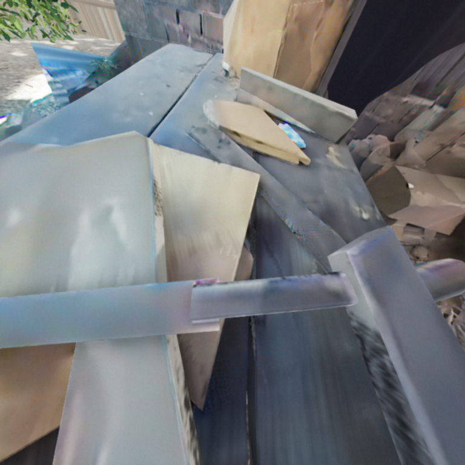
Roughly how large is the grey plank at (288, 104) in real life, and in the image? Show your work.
Physical size ≈ 28.6 cm
Opposite edges: (238, 84), (350, 129)
Apparent size = √((350 − 238)² + (129 − 84)²) = 121 px
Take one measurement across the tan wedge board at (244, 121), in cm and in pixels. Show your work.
Physical size ≈ 22.0 cm
Opposite edges: (203, 104), (292, 141)
Apparent size = √((292 − 203)² + (141 − 104)²) = 96 px
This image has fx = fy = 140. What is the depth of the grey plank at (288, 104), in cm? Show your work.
Depth = focal length × physical size / apparent size = 140 × 28.6 / 121 = 33.1 cm
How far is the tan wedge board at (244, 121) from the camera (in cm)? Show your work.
Depth = focal length × physical size / apparent size = 140 × 22.0 / 96 = 32.1 cm
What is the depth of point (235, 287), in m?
0.067
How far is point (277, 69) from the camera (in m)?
0.435
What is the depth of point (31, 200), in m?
0.094
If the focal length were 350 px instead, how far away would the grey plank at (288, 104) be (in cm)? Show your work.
Depth = focal length × physical size / apparent size = 350 × 28.6 / 121 = 82.7 cm
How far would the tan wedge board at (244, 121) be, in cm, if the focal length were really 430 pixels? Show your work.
Depth = focal length × physical size / apparent size = 430 × 22.0 / 96 = 98.5 cm
